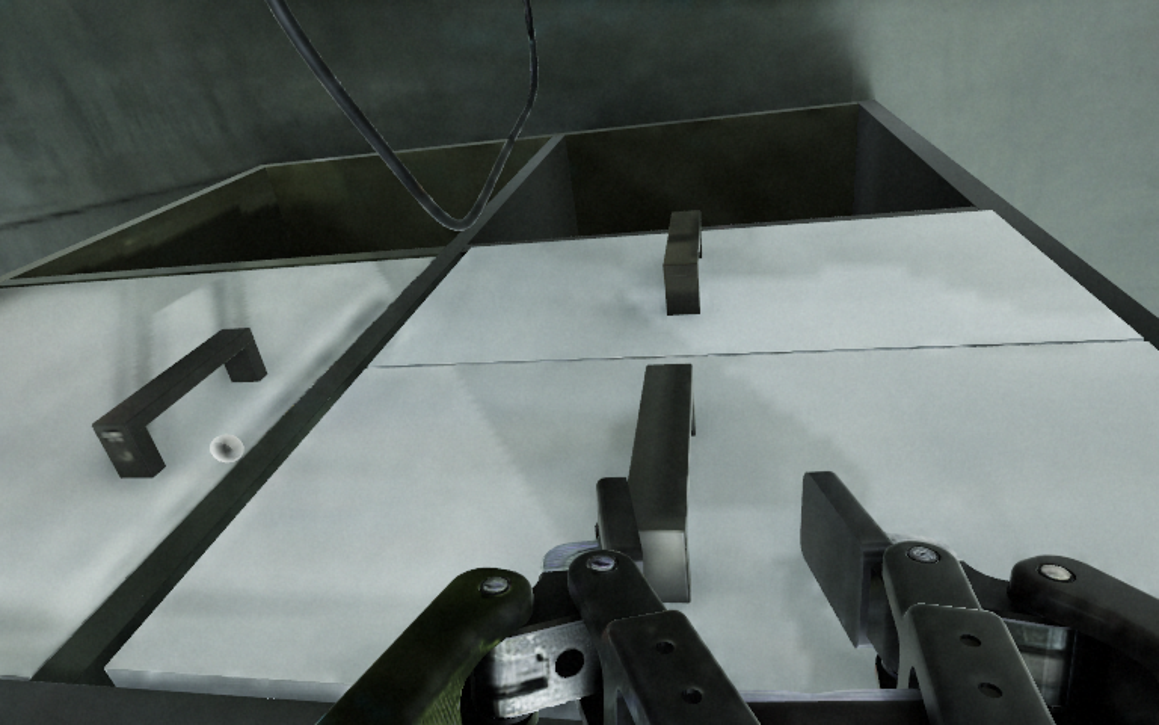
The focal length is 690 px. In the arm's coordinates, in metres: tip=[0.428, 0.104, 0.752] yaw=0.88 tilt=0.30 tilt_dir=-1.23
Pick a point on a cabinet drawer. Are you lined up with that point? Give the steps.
Cabinet drawer: at (681, 275)
Going straight down, the gripper lands at: (710, 88)
Gap right in the picture ~ -0.013 m
Gap up in the picture ~ -0.009 m
Picture right, in the arm's axes = (cos(yaw), sin(yaw)) = (cos(0.88), sin(0.88)) = (0.637, 0.771)
Picture up, in the arm's axes = (-sin(yaw), cos(yaw)) = (-0.771, 0.637)
Move = gap right * picture right + gap up * picture up = -0.013 * (0.637, 0.771) + (-0.009) * (-0.771, 0.637) = (-0.001, -0.016) m
New position = tip + move = (0.428, 0.104) + (-0.001, -0.016) = (0.427, 0.088) m
Length of the move = sqrt((-0.001)**2 + (-0.016)**2) = 0.016 m
Lined up (within 0.02 m)? 0.016 < 0.02, so yes
